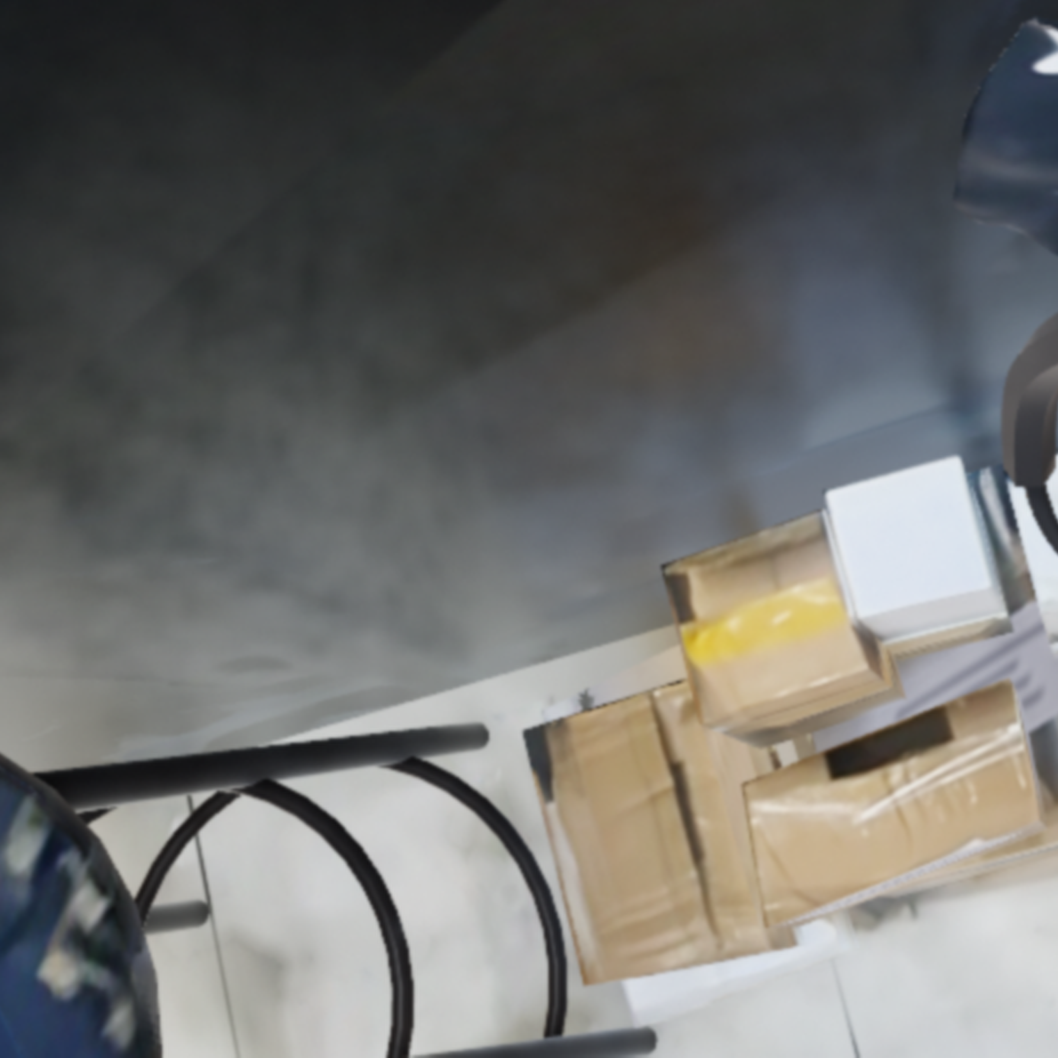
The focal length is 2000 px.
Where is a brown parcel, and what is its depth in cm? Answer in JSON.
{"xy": [933, 764], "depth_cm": 123.5}
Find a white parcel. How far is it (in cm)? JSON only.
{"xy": [949, 574], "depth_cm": 118.2}
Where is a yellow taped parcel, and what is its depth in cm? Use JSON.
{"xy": [791, 659], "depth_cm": 120.3}
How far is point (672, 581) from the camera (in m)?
1.23
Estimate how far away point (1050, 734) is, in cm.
136.4
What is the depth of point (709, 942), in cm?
135.9
